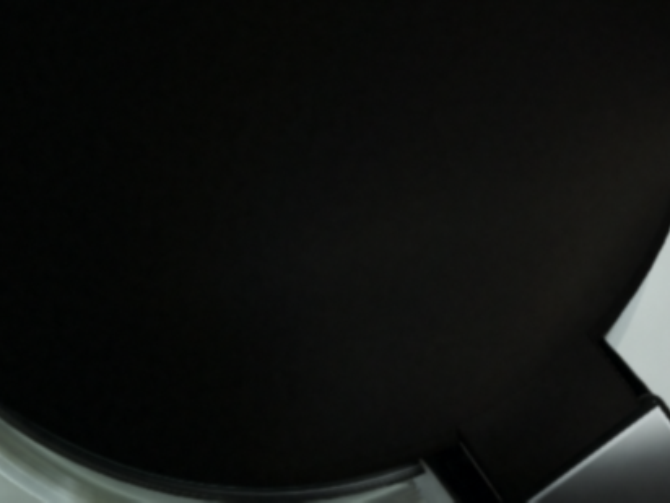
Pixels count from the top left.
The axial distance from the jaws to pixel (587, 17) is 4.4 centimetres.
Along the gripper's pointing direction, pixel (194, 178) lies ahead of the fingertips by 2.7 centimetres.
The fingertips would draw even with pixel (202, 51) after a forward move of 3.9 centimetres.
